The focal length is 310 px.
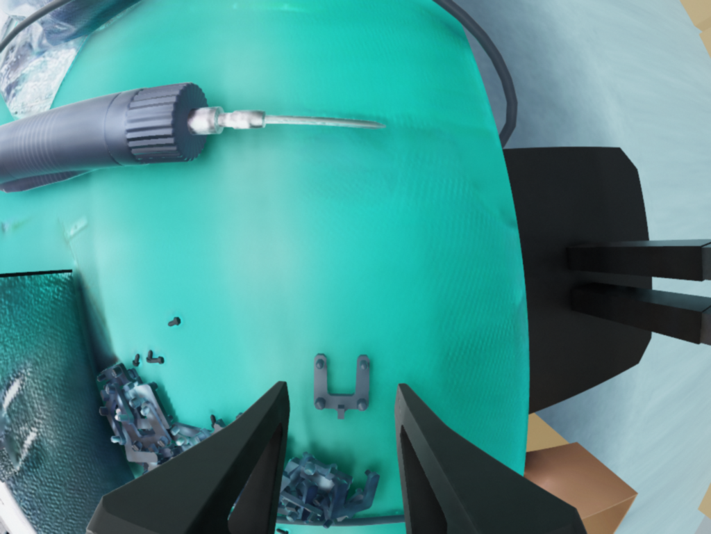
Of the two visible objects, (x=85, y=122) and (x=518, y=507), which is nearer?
(x=518, y=507)

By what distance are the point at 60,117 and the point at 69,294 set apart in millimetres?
84

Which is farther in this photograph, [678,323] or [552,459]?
[552,459]

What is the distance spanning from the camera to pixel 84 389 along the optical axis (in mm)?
105

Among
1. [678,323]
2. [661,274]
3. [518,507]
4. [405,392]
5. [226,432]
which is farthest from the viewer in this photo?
[661,274]

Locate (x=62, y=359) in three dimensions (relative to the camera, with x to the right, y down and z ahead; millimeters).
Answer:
(-136, 43, 96)

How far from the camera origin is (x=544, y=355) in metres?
0.601

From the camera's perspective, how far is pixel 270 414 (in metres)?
0.080

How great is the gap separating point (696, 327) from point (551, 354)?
0.366 m

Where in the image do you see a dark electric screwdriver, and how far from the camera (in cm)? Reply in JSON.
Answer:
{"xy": [94, 140], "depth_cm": 8.6}

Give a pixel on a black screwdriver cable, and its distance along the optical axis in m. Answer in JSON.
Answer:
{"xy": [505, 73], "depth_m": 0.117}

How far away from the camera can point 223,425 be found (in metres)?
0.118

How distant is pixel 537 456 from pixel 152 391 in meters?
0.737

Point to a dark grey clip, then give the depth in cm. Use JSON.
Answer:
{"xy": [131, 385], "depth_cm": 11.0}

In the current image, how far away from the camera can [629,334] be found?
605 mm

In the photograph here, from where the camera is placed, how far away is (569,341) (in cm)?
60.1

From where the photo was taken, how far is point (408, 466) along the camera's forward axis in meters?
0.084

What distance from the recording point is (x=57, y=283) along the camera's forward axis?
0.101 m

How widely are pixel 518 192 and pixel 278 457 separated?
65.5 centimetres

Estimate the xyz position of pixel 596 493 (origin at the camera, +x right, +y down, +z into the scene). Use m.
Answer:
(0.458, 0.429, 0.359)
